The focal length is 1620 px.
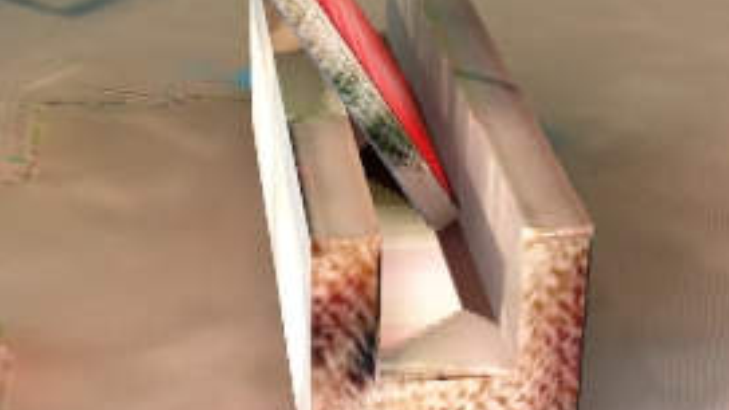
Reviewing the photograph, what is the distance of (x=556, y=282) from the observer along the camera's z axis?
12.39 inches

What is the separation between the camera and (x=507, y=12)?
58.7cm

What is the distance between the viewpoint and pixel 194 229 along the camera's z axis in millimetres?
435

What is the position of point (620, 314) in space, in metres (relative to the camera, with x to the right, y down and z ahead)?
(0.063, 0.027, 0.398)

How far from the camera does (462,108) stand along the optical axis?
368mm

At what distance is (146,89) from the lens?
51.9 centimetres

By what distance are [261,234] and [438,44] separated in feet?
0.248

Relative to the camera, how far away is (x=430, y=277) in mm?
356

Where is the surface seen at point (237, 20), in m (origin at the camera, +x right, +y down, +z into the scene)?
(-0.046, -0.066, 0.577)

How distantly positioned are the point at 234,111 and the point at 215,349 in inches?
5.44

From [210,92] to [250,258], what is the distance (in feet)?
0.363

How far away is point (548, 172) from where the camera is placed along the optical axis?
0.332m

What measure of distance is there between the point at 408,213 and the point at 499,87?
0.038m

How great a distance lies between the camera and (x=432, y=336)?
0.334 meters

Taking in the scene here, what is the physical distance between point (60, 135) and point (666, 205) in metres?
0.181

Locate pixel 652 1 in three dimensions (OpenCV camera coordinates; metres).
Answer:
(0.107, -0.076, 0.599)

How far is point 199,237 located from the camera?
431 mm

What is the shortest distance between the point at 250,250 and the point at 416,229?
6.5 centimetres
